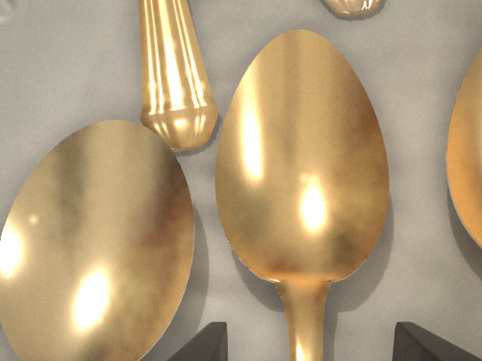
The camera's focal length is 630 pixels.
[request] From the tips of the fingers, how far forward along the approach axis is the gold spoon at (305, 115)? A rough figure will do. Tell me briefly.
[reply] Approx. 0.04 metres.
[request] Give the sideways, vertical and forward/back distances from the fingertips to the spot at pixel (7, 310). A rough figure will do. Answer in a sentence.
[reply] Move the gripper 0.06 metres left, 0.00 metres up and 0.01 metres forward.
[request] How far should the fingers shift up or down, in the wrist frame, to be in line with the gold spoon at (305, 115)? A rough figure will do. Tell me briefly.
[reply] Roughly 0.03 metres up.
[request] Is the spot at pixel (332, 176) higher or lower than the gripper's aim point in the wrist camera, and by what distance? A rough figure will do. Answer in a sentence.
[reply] The spot at pixel (332, 176) is 0.02 metres up.
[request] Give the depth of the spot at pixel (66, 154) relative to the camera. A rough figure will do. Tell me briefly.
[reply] Roughly 0.13 metres.
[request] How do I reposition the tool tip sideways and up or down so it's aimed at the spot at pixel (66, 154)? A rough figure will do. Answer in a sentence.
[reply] Correction is 0.05 metres left and 0.03 metres up.
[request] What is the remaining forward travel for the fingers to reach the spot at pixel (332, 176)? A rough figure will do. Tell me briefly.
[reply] Estimated 0.03 metres.
